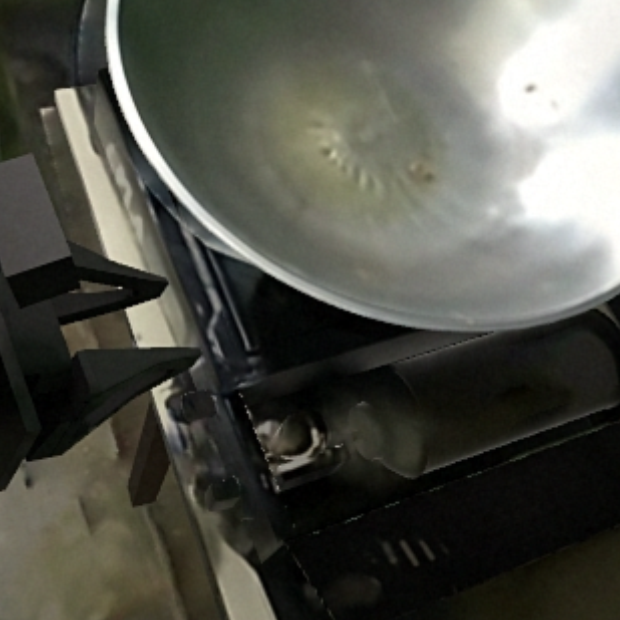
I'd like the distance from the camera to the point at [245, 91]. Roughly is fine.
approximately 52 cm

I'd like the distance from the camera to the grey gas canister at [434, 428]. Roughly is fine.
approximately 47 cm

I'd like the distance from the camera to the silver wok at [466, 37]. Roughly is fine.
approximately 57 cm

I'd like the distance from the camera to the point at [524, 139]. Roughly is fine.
approximately 55 cm

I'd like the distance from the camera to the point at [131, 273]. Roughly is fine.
approximately 39 cm

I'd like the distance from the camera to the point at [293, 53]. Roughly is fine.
approximately 55 cm

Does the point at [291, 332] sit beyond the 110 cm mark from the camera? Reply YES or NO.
NO

